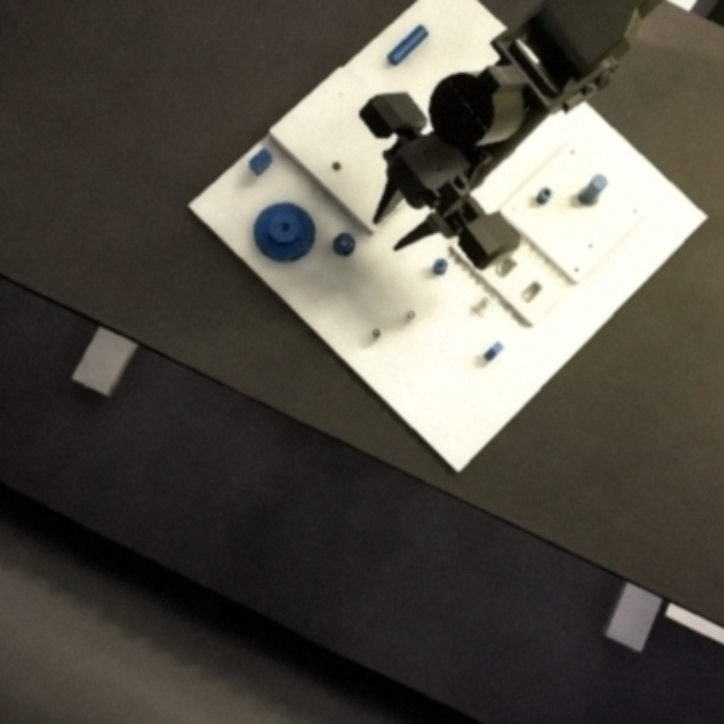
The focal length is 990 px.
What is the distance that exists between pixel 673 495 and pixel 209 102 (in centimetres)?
62.3

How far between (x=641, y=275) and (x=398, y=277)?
254 millimetres

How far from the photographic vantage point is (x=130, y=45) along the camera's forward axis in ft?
3.454

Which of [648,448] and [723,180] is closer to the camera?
[648,448]

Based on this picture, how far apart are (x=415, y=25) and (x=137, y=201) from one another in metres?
0.351

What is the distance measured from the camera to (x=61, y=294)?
99.1 cm

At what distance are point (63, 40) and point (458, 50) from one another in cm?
41.5

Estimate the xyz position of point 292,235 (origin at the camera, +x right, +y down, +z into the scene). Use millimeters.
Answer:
(-69, -125, 990)

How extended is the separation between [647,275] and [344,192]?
324 millimetres

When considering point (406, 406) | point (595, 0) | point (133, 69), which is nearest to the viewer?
point (595, 0)

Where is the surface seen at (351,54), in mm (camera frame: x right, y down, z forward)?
(-11, -327, 1066)

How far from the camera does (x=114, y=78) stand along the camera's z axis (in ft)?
3.425

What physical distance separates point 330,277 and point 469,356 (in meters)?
0.161

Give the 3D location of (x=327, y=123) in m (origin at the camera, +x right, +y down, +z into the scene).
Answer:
(-0.035, -0.244, 1.026)

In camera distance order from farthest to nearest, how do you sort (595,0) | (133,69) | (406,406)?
(133,69) → (406,406) → (595,0)

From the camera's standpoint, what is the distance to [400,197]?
0.955 metres

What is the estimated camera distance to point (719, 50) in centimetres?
109.5

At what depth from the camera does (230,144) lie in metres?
1.036

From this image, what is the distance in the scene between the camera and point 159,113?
103.9cm

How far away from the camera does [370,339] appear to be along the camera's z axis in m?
0.993

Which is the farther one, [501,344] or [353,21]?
[353,21]

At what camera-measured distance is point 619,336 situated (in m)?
1.017

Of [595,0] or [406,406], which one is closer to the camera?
[595,0]
